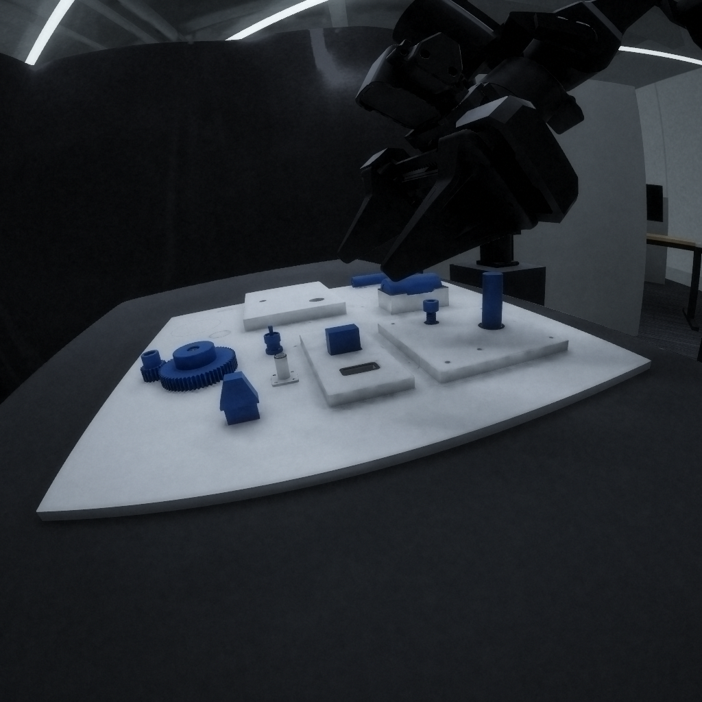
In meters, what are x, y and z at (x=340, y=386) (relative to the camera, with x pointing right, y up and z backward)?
(-0.006, -0.020, -0.196)

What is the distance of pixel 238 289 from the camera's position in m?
0.640

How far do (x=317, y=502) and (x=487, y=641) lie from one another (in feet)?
0.274

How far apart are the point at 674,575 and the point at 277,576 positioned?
13.6 cm

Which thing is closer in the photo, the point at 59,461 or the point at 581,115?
the point at 59,461

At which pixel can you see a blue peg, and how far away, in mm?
[490,297], 252 mm

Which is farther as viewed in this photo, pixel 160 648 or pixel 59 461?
pixel 59 461

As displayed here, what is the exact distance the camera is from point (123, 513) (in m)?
0.124

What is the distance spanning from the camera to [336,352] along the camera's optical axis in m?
0.242

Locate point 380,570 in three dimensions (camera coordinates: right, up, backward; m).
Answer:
(0.009, -0.071, -0.101)

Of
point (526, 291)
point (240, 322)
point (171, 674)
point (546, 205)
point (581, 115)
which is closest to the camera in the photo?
point (171, 674)

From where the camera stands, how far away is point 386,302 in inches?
14.06

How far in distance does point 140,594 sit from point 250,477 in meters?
0.069

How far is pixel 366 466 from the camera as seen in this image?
0.484 ft

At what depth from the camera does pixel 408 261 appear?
0.169m

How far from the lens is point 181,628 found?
0.258ft

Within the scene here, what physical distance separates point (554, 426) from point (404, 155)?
0.220 meters

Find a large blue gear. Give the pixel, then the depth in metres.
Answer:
[201, 373], 0.230 metres

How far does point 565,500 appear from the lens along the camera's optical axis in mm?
114

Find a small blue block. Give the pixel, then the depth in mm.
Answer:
(240,408), 183 mm
